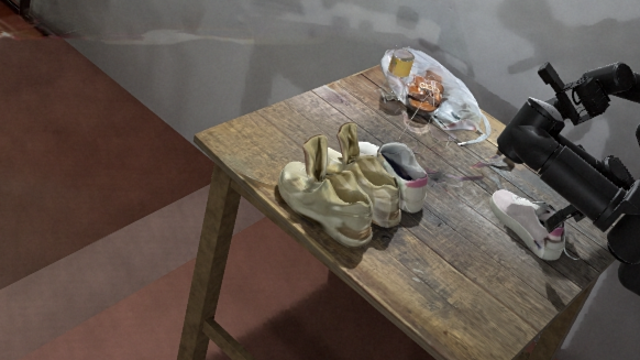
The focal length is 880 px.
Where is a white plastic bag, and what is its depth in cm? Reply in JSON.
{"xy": [462, 111], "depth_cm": 259.4}
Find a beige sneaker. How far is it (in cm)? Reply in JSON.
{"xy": [350, 202], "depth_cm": 212.5}
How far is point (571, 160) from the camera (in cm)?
174.0
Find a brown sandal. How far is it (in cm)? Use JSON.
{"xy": [418, 89], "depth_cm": 260.0}
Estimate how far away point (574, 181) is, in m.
1.727
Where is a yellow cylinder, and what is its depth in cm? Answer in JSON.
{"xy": [394, 85], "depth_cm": 258.1}
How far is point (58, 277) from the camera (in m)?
3.049
